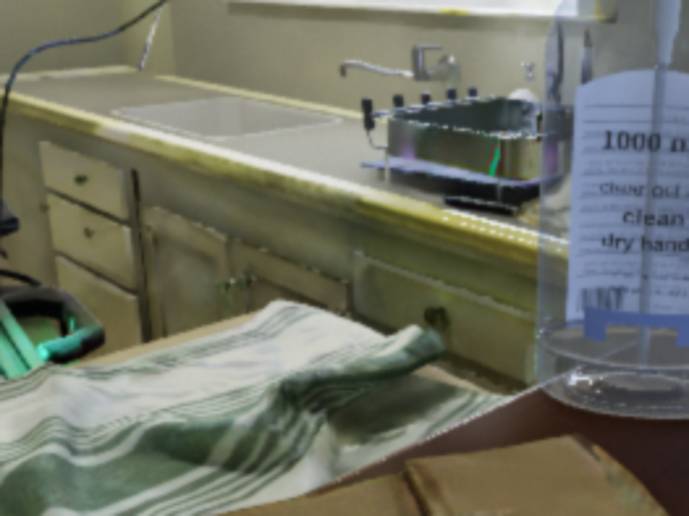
### How far back from the lens is the metal rectangular container at x=462, y=150 in centimeters? Just the number.
142

### How far away from the viewer does point x=252, y=289 sit in centimeters? Just the number.
187

### Report the depth difference of point x=1, y=449 with respect to point x=609, y=501. Answer in centimeters. Just the number.
36

### Q: distance between point x=1, y=449 and point x=247, y=352 in centimeters? Just the number.
25

### Tell me if point x=247, y=352 is nearer to the camera than 200 centimeters. Write 1 for yes and 0 for no.
1

